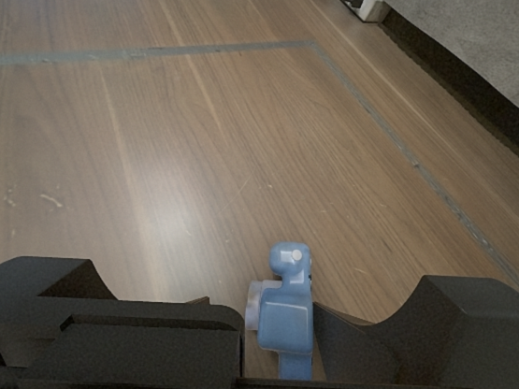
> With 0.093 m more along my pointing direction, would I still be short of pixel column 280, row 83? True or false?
True.
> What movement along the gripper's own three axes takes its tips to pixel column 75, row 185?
Left 0.171 m / up 0.070 m / forward 0.056 m.
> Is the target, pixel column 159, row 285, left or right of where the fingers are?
Left.
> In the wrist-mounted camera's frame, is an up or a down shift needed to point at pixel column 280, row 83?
Up.
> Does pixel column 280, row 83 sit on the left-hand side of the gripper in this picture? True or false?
False.
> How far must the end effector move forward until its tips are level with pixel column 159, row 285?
~0.016 m.
